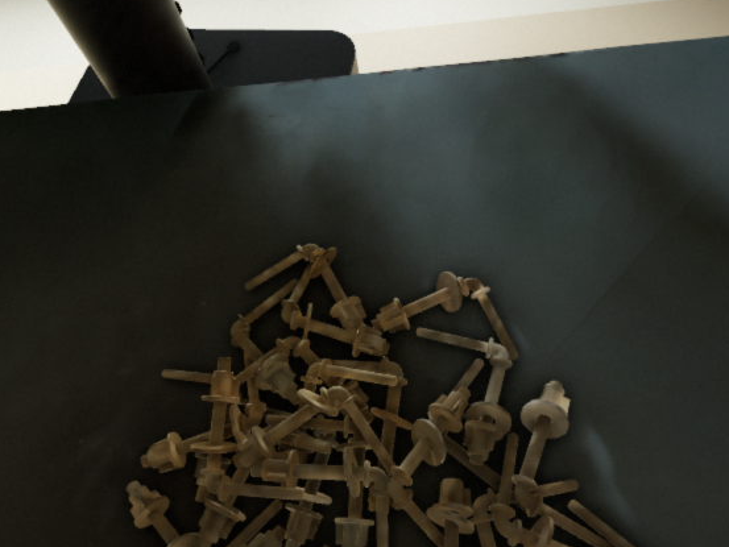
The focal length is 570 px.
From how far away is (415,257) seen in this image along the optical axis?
1.450ft

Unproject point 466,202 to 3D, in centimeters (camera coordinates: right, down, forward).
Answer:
(8.1, -5.7, 46.1)

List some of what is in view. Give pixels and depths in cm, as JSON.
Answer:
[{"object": "tan plastic hardware", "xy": [247, 454], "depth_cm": 35.1}, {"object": "tan plastic fastener", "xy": [460, 501], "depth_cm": 34.1}]

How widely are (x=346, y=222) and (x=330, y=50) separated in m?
0.785

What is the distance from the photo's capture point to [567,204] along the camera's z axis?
449 millimetres

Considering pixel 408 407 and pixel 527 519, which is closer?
pixel 527 519

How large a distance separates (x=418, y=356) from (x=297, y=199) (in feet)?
0.563

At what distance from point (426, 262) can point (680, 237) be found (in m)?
0.186

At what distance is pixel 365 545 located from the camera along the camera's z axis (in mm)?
346

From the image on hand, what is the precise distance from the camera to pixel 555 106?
0.497 m

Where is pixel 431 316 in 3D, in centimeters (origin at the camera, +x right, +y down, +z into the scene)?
(4.9, 3.2, 41.7)

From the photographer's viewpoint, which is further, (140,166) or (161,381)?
(140,166)

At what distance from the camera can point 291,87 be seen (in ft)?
1.788

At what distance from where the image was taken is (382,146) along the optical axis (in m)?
0.498

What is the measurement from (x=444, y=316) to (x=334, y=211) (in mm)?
129

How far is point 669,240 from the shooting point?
42.5 centimetres

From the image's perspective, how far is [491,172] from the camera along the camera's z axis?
47.2 centimetres
